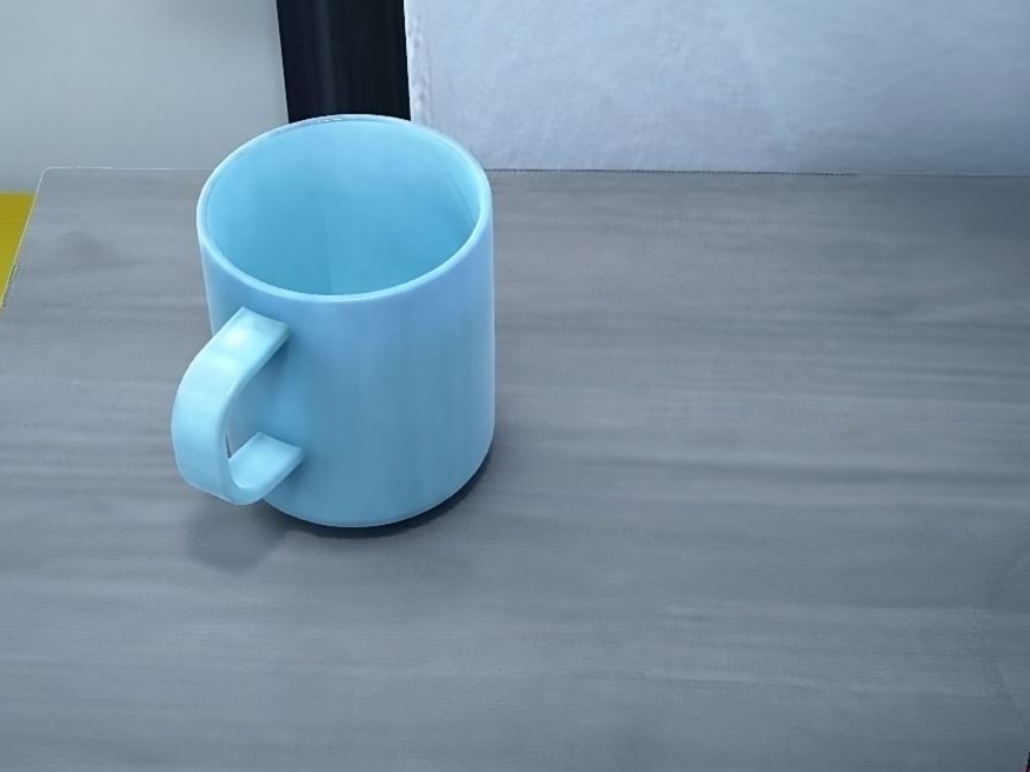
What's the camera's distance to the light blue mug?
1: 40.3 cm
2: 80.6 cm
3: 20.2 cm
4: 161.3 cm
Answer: 2
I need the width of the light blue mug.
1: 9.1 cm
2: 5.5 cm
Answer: 1
